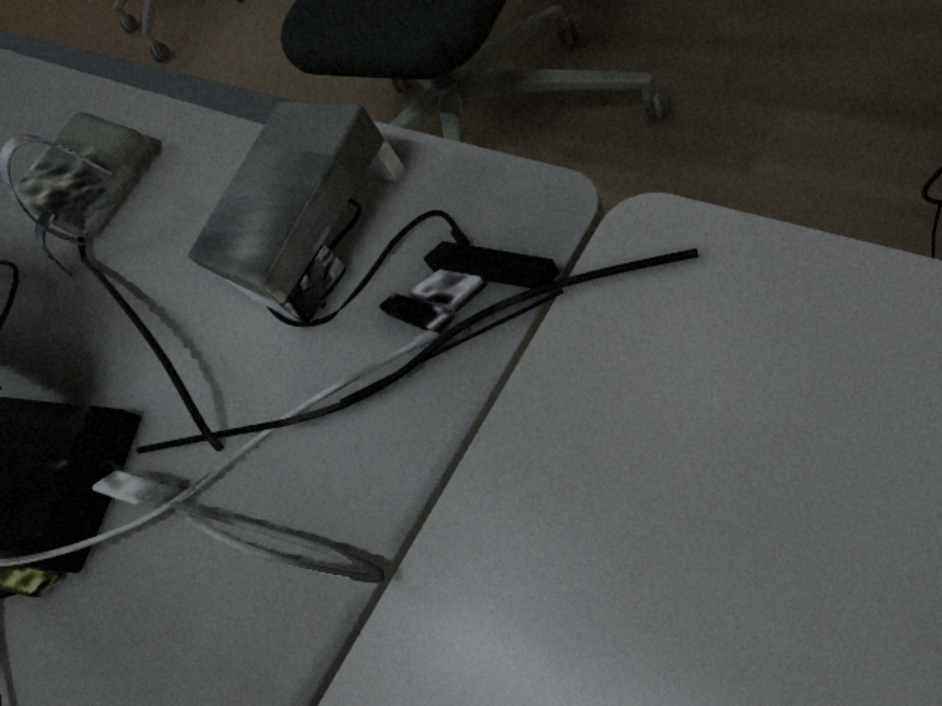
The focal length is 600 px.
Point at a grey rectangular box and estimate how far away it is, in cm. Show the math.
Pixel: (327, 158)
Endpoints: (234, 282), (342, 103)
Apparent size = √((342 − 234)² + (282 − 103)²) = 209 px
Real size ≈ 16.2 cm
Depth = focal length × real size / apparent size = 600 × 16.2 / 209 = 46.5 cm
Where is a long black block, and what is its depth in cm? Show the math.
Pixel: (518, 264)
Endpoints: (427, 255), (557, 276)
Apparent size = √((557 − 427)² + (276 − 255)²) = 132 px
Real size ≈ 9.8 cm
Depth = focal length × real size / apparent size = 600 × 9.8 / 132 = 44.5 cm
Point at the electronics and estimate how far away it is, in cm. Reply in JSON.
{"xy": [78, 150], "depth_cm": 67.4}
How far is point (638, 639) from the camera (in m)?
0.313
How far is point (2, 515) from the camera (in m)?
0.506
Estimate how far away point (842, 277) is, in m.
0.344
